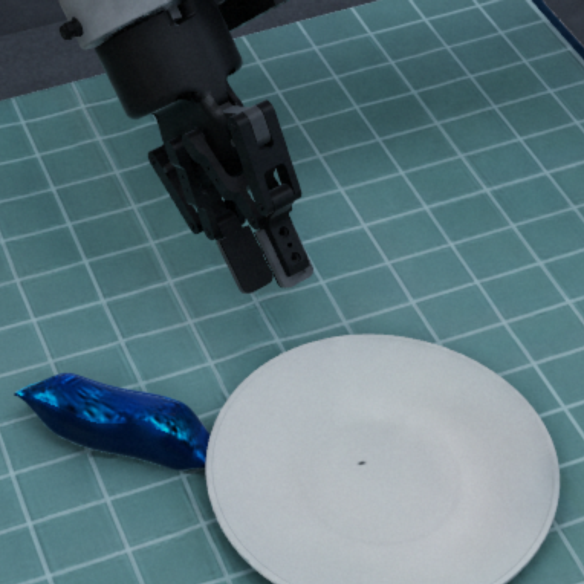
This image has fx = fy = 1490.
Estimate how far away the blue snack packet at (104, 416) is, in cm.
89.8
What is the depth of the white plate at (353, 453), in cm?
86.1
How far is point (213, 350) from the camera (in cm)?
95.6
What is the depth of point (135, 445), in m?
0.88
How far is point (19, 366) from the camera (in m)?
0.95
